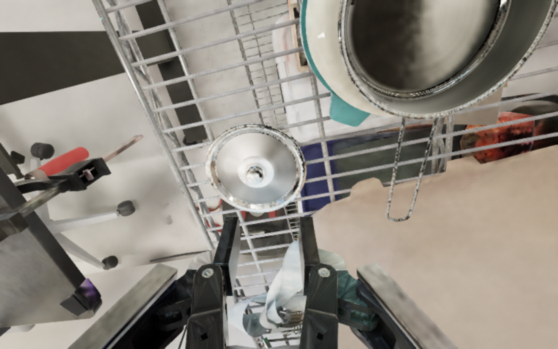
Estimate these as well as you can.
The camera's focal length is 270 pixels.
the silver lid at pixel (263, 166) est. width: 9.8 cm
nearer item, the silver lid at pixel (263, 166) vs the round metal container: the round metal container
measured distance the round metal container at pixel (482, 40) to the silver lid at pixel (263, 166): 18.2 cm
